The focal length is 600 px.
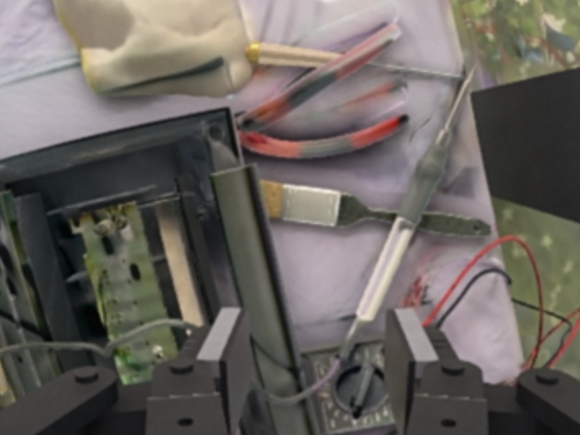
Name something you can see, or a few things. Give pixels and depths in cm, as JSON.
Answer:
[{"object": "paint brush", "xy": [345, 213], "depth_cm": 38.8}, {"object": "dark grey cable", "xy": [169, 322], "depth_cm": 31.0}, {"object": "screwdriver", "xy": [260, 56], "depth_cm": 37.0}, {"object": "soldering iron", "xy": [432, 167], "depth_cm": 36.9}]

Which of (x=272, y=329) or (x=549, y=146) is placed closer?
(x=272, y=329)

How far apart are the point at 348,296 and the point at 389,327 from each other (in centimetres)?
25.3

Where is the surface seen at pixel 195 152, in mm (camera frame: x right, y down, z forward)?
(-59, -40, 370)

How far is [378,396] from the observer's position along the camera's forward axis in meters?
0.39

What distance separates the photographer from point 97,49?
14.37 inches

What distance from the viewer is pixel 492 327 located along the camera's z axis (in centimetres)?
40.5

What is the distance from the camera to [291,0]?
0.38 m

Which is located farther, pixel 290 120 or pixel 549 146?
pixel 549 146

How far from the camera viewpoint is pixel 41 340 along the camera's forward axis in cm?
35.1

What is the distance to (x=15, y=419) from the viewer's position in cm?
9.3

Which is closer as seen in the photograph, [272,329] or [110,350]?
[110,350]

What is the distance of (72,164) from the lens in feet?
1.24

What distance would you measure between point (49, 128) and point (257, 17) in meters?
0.16

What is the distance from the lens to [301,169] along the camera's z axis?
0.39m

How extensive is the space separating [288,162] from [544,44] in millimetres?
749

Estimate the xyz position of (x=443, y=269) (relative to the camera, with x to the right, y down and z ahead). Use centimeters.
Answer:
(10.5, 3.5, 39.9)

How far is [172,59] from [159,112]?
0.125ft
